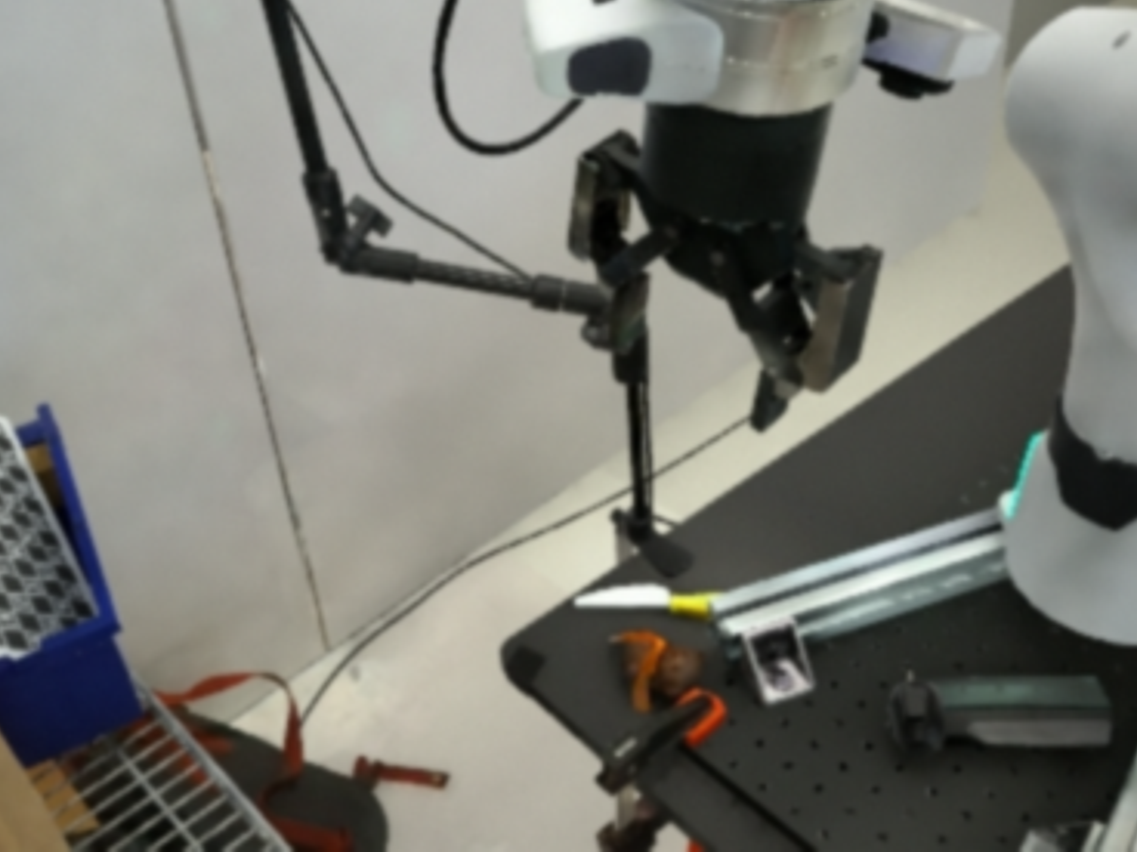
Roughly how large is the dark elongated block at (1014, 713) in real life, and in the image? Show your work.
True size: about 14.1 cm
Endpoints: (890, 713), (1112, 713)
Apparent size = 1112 - 890 = 222 px
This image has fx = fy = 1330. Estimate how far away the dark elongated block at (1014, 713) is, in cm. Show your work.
Depth = focal length * true size / apparent size = 1330 * 14.1 / 222 = 84.5 cm
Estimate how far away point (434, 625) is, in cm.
208.3
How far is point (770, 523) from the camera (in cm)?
109.6
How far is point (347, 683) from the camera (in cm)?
200.7
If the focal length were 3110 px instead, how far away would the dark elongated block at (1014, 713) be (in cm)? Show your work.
Depth = focal length * true size / apparent size = 3110 * 14.1 / 222 = 197.5 cm
